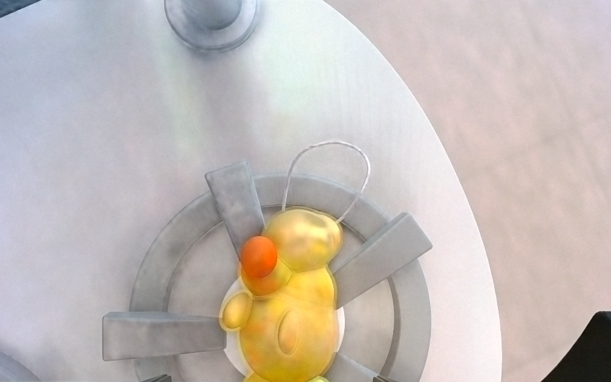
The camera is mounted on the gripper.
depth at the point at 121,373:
20.0 centimetres
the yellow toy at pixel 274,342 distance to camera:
15.4 centimetres
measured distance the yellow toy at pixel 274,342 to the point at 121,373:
9.0 centimetres
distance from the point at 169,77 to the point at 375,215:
11.1 centimetres
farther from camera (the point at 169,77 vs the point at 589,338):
the point at 169,77
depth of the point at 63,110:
19.9 centimetres
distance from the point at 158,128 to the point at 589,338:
18.3 centimetres
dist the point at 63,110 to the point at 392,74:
14.9 centimetres
